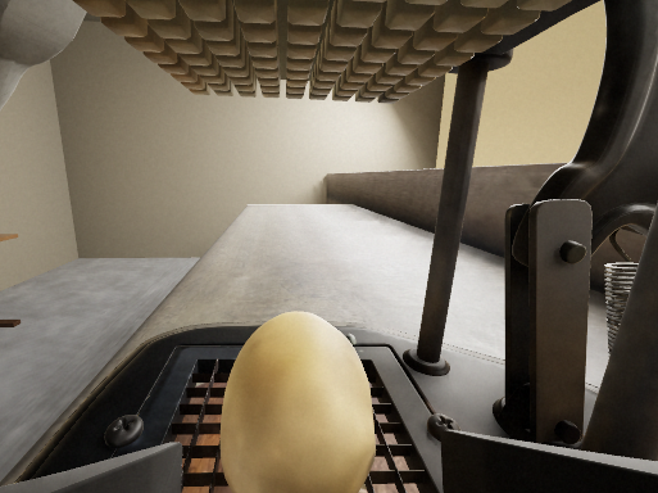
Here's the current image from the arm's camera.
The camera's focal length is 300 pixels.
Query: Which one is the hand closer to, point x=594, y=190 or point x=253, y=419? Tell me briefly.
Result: Should be point x=253, y=419.
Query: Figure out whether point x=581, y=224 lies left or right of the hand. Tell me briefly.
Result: Right, no doubt.
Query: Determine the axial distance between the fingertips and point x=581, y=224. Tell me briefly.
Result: Approximately 0.031 m.
